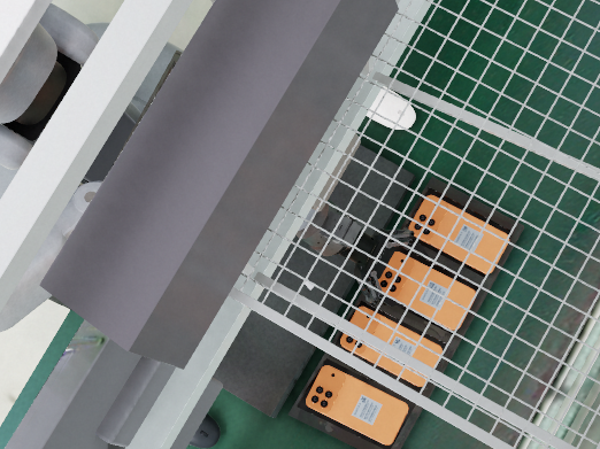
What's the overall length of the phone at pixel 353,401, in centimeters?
16 centimeters.
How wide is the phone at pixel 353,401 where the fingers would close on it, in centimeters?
8 centimeters.
